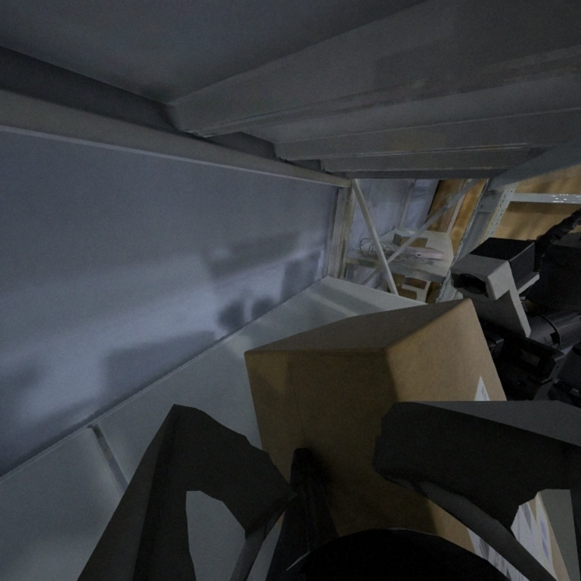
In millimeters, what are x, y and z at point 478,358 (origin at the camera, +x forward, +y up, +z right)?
(117, -40, 111)

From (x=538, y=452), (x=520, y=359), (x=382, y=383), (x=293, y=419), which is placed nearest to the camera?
(x=538, y=452)

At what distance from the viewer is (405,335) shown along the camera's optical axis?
2.88 inches

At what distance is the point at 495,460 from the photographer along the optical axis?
0.046 ft

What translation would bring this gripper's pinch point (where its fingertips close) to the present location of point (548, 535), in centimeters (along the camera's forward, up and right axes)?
(1.9, -6.2, 14.3)

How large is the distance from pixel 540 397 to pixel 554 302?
91 millimetres

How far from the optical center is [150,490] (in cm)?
1.3

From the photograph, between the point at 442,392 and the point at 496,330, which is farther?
the point at 496,330

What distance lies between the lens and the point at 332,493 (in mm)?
84

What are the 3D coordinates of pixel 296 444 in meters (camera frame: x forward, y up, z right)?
(0.100, -0.078, 0.003)

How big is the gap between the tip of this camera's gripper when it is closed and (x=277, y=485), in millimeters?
107

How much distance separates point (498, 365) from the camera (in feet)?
0.59

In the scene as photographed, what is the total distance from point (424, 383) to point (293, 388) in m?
0.06

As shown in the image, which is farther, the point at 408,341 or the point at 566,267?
the point at 566,267

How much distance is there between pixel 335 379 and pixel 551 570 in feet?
0.54

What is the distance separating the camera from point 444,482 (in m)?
0.01

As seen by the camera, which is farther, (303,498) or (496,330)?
(496,330)

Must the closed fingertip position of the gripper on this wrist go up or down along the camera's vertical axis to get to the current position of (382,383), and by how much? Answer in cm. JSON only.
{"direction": "up", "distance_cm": 5.1}

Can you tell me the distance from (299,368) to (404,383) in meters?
0.04

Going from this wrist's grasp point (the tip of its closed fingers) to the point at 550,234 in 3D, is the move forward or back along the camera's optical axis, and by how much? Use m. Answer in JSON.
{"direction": "forward", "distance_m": 0.062}

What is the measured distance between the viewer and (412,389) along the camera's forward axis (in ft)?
0.20

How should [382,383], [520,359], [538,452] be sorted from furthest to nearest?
[520,359] > [382,383] > [538,452]

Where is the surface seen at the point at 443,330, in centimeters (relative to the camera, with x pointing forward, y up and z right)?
(9.2, -1.9, 7.2)

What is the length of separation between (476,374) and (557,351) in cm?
11.7

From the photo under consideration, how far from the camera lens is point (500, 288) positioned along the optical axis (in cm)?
15.2

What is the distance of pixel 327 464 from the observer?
85 mm
